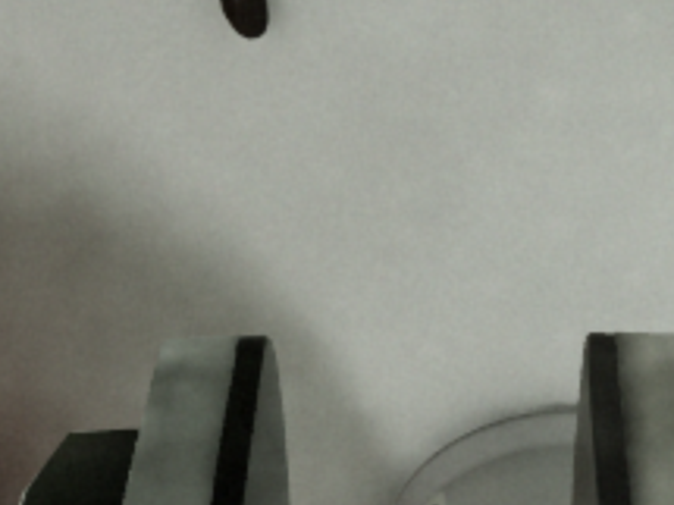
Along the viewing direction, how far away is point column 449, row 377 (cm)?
20.4 cm.
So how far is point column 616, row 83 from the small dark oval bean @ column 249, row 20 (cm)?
3.9 cm.
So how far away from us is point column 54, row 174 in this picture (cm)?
19.0 cm.
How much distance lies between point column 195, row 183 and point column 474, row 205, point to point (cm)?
3.1 cm.
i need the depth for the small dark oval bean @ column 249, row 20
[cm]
17.4 cm.
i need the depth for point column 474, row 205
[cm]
19.0 cm.
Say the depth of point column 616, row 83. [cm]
18.0 cm.
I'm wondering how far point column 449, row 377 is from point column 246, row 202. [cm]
3.4 cm.
